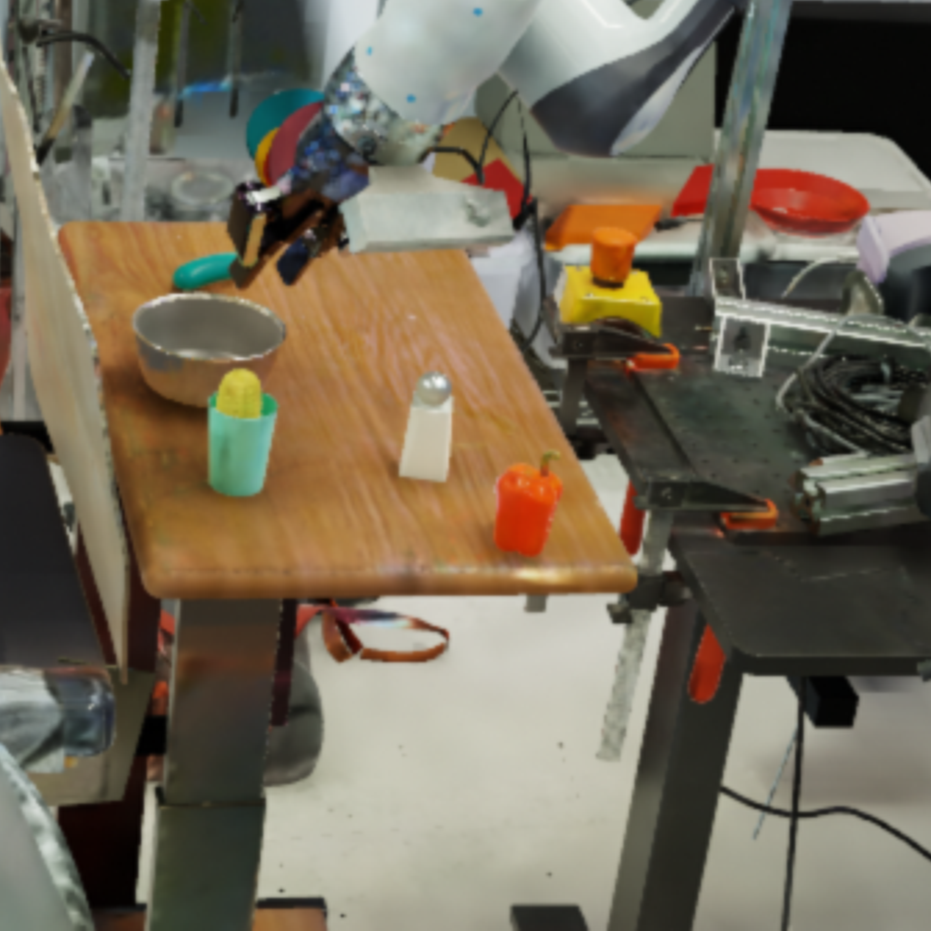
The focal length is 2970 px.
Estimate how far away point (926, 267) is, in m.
2.586
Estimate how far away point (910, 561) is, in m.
2.231
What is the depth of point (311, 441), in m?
2.218
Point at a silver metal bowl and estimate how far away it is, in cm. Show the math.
Pixel: (220, 325)
Endpoints: (135, 350), (279, 350)
Size in pixels = 279 − 135 = 144 px
Physical size ≈ 10.9 cm
Distance = focal length × physical size ÷ size in pixels = 2970 × 10.9 ÷ 144 = 224.8 cm
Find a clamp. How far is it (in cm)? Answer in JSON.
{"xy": [699, 489], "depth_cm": 222.3}
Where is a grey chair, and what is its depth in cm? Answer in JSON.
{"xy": [4, 885], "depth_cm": 168.2}
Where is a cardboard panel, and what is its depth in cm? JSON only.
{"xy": [70, 414], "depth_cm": 227.9}
